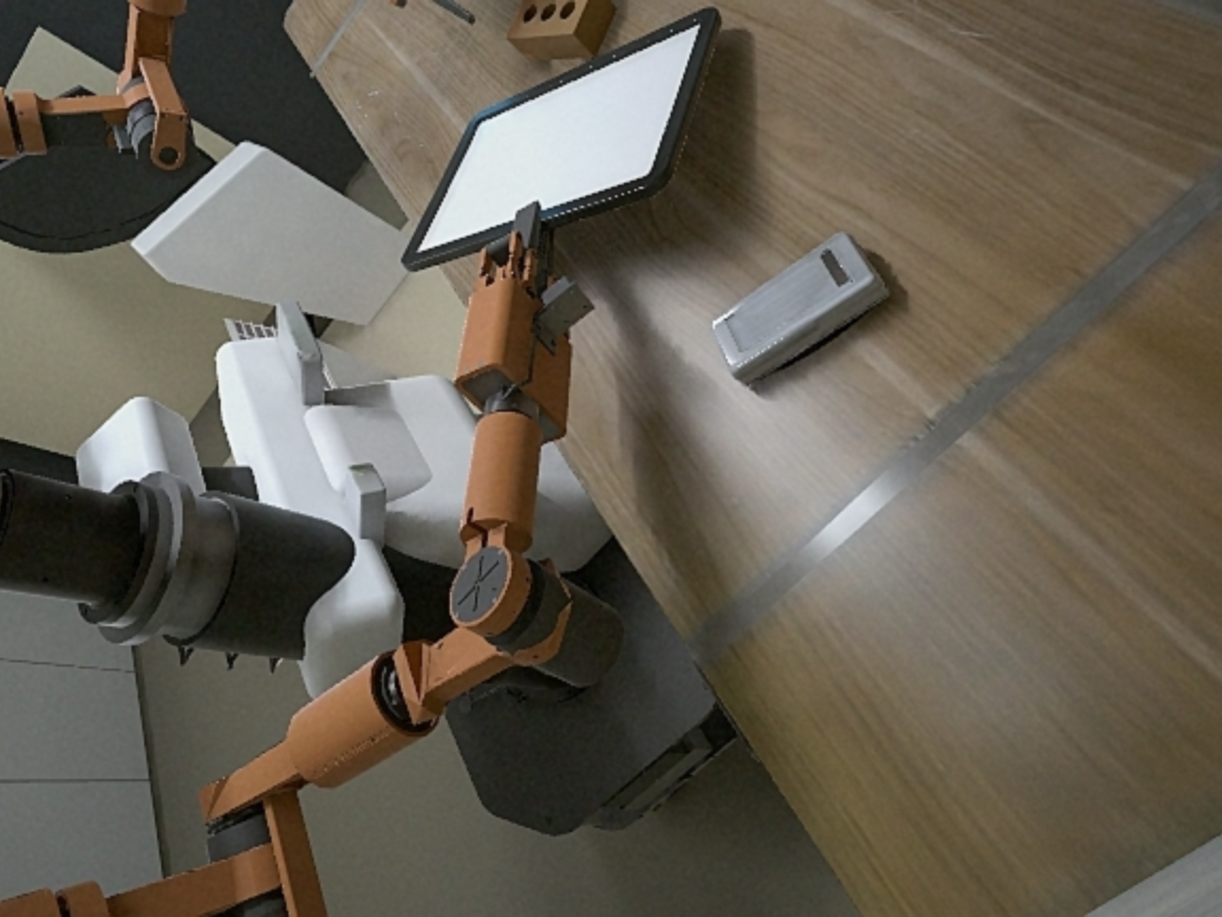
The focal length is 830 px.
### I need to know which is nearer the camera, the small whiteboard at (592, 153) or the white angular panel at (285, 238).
the small whiteboard

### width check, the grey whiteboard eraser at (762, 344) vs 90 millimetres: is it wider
no

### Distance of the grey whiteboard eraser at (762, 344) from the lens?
561 millimetres

